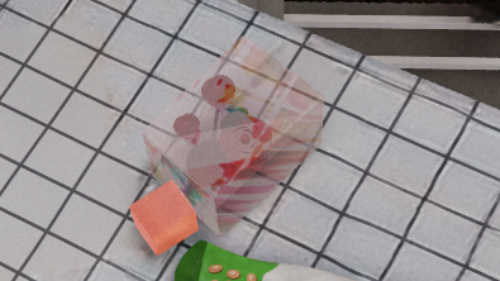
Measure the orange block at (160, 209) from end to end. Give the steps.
Real span ~ 4.4 cm
Edge pixels: (149, 192), (180, 241)
Span in the image = sqrt((180 - 149)**2 + (241 - 192)**2) = 58 px
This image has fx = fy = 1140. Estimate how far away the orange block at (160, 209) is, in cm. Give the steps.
Distance = focal length * real span / span in the image = 1140 * 4.4 / 58 = 86.5 cm
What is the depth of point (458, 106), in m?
0.869
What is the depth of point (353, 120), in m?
0.873
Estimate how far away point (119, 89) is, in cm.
90.4
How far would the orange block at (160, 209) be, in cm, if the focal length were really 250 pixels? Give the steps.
Distance = focal length * real span / span in the image = 250 * 4.4 / 58 = 19.0 cm
